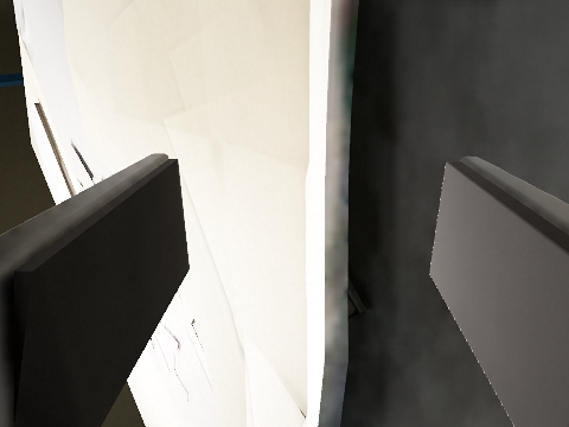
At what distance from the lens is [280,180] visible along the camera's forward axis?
259 millimetres

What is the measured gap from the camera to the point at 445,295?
0.084 metres

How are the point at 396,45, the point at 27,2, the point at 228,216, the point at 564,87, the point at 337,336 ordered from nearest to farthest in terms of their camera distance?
the point at 337,336
the point at 564,87
the point at 396,45
the point at 228,216
the point at 27,2

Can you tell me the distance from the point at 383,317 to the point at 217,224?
0.595ft

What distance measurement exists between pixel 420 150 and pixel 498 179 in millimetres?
149

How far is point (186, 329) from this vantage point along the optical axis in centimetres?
68.6

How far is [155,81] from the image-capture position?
1.281 ft

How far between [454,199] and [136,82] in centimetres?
42.4

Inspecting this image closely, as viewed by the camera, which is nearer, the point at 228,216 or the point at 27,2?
the point at 228,216

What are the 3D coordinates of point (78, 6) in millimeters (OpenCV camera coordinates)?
(-287, -289, 554)

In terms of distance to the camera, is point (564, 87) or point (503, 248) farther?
point (564, 87)

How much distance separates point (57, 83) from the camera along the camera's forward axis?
0.909 meters

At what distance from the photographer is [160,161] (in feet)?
0.277

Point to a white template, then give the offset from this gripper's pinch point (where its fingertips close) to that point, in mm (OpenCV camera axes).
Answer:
(166, 346), offset (-257, 283, 751)

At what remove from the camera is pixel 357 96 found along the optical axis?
235mm

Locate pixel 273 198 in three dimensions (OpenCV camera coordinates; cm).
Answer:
(-0.8, -1.0, 27.4)

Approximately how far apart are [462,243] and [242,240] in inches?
10.94

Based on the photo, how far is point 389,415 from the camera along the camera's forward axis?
0.989 ft
